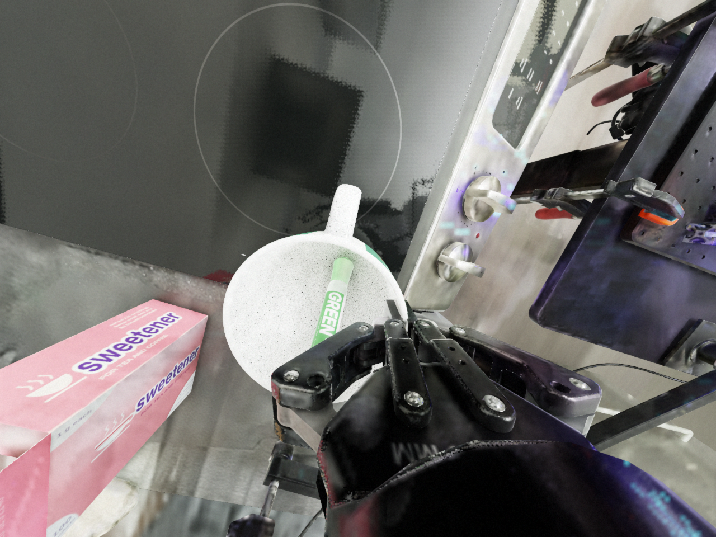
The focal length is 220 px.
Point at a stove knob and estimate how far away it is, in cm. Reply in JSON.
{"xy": [480, 191], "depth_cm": 22.6}
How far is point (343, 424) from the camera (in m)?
0.067
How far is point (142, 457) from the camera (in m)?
0.329
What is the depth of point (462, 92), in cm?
21.3
